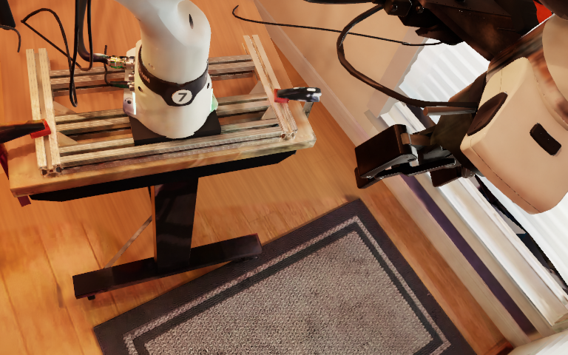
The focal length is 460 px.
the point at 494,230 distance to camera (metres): 1.67
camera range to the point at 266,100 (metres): 1.01
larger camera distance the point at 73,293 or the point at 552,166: point at 73,293
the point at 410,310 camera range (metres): 1.71
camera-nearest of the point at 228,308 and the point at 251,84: point at 251,84
